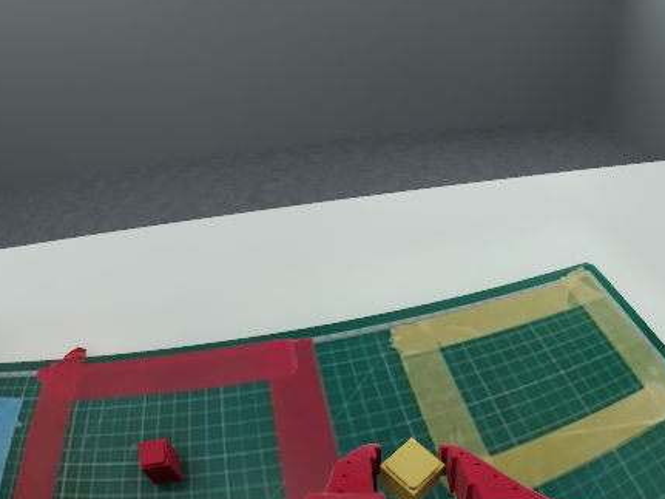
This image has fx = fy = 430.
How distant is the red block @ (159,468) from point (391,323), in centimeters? I get 16.8 cm.
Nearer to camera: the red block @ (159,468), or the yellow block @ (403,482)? The yellow block, I think.
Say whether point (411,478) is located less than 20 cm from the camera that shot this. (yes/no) yes
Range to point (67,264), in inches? 14.1 in, roughly.
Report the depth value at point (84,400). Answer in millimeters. 237 mm.
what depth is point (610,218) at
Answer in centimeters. It's 35.8 cm away.
